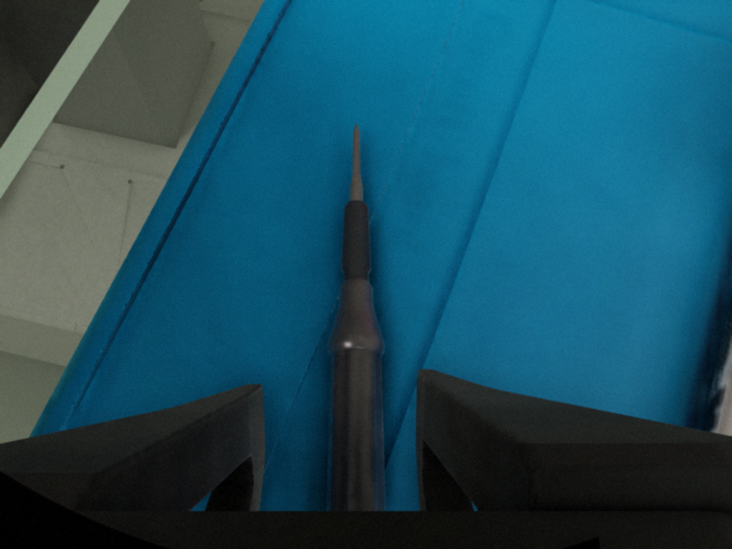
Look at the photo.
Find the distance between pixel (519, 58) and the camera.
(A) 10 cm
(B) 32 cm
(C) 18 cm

C

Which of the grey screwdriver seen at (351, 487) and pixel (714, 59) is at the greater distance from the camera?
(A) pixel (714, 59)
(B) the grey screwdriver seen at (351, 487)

A

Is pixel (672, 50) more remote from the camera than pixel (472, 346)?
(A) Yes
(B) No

A

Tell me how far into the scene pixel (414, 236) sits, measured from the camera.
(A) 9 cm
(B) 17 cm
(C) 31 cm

B

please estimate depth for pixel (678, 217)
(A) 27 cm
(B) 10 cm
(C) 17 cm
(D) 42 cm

C

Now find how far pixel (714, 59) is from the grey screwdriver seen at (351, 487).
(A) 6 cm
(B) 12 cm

B

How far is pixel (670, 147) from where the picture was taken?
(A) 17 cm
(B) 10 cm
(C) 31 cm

A

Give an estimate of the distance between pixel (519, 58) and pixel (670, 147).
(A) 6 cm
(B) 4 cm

B

